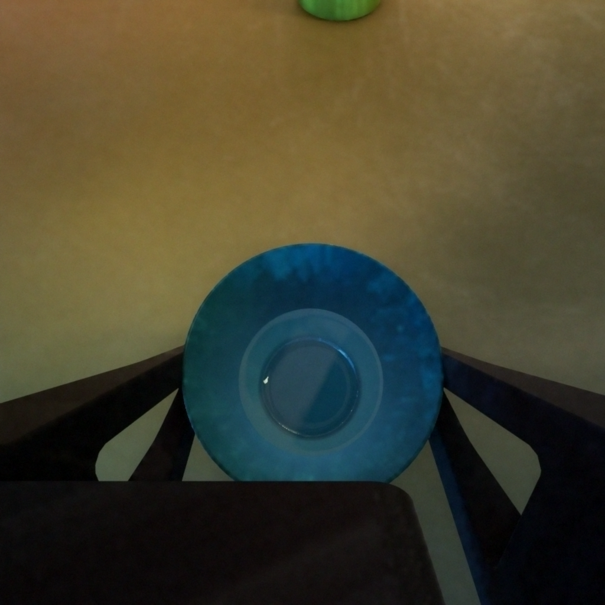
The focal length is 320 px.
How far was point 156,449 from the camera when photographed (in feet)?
0.301

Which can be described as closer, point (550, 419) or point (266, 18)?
point (550, 419)

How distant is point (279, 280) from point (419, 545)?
0.096m

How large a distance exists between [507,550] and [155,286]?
0.626 feet

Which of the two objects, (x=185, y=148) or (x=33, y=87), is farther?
(x=33, y=87)

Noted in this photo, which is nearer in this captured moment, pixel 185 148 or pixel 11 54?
pixel 185 148

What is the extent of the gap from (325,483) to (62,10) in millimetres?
438

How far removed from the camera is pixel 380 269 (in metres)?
0.105

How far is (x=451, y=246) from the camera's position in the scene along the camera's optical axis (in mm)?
198

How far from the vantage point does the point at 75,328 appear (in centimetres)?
18.3

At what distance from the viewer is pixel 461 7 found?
0.282m

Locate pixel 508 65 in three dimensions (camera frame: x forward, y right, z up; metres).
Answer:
(0.254, 0.164, 0.188)

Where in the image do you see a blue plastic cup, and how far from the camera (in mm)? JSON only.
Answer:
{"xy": [316, 348], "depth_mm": 138}

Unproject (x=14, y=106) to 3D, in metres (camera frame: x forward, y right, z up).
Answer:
(0.246, -0.222, 0.151)

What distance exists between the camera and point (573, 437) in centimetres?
5.0

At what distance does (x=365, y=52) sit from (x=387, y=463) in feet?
1.002

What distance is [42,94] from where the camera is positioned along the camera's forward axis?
25.1cm

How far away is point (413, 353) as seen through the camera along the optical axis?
107 millimetres
